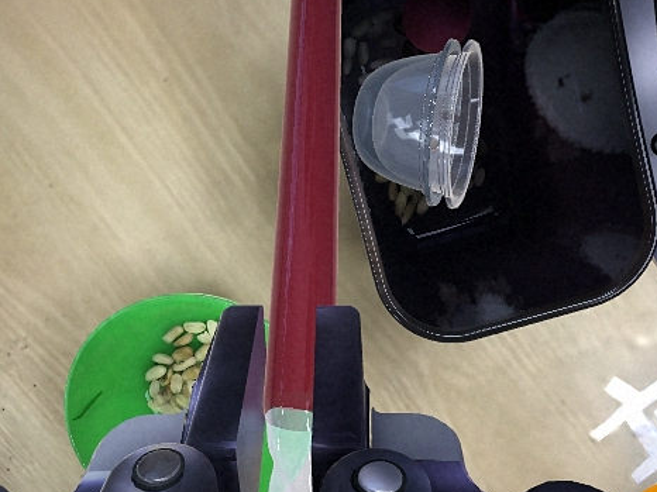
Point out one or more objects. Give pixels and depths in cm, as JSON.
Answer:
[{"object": "red stick", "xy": [291, 391], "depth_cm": 9.8}, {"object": "clear plastic cup", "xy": [387, 121], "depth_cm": 34.8}, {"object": "dark red ball", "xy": [427, 3], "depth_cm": 36.8}, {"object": "green bowl", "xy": [97, 378], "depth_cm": 41.4}]

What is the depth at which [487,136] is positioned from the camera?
42.1cm

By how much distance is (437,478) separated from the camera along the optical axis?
7.2 centimetres

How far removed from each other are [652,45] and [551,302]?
4.58 inches

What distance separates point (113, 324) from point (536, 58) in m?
0.29

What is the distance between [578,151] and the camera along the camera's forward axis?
0.32 metres

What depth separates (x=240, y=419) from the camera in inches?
3.08

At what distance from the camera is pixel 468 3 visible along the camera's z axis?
0.38 metres

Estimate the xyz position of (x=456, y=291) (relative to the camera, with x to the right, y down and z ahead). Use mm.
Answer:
(69, 24, 331)

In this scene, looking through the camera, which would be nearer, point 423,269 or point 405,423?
point 405,423

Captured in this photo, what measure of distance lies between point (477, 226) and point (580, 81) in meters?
0.15

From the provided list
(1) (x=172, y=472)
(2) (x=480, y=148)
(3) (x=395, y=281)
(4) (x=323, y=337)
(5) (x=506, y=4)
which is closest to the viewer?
(1) (x=172, y=472)

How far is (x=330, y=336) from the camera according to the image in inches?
3.77

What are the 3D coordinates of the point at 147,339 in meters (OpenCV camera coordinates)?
(-0.126, 0.065, 0.437)

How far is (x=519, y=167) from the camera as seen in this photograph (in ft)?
1.36

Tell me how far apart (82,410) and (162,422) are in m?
0.36

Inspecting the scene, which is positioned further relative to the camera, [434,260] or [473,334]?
[434,260]

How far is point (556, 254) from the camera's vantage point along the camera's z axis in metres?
0.34
